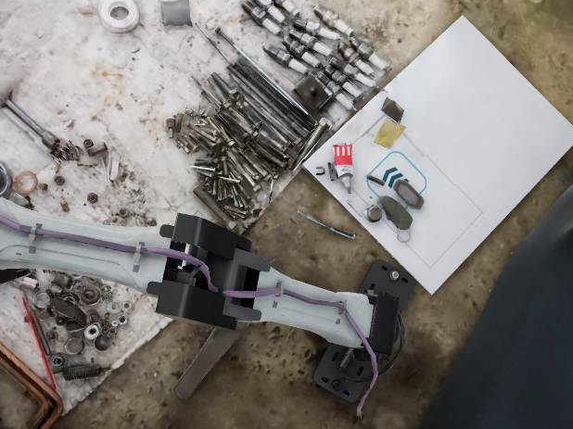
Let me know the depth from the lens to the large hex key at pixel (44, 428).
88.7 cm
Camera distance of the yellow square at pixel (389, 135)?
102.7 cm
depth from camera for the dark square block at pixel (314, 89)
101.3 cm
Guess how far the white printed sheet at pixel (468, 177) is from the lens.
103.9 cm
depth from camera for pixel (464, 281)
101.5 cm
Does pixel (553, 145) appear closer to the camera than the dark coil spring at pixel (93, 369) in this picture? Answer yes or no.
no
